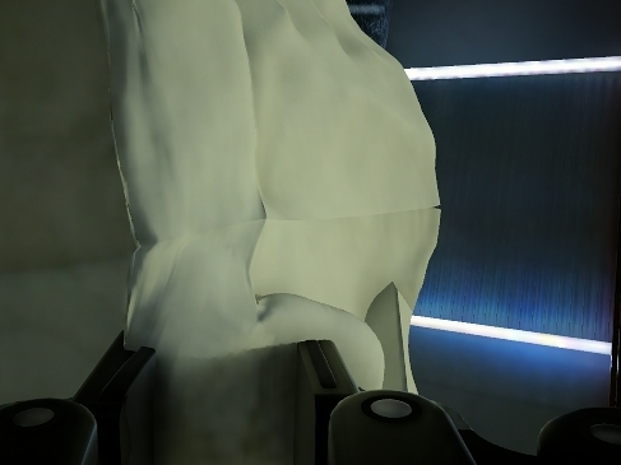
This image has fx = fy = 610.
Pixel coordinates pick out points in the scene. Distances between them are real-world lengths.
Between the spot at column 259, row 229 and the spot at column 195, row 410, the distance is 2.9 centimeters.
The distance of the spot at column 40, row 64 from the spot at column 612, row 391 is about 147.2 centimeters.
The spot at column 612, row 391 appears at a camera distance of 139.9 centimeters.
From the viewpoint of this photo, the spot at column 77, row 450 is 5.3 centimeters away.
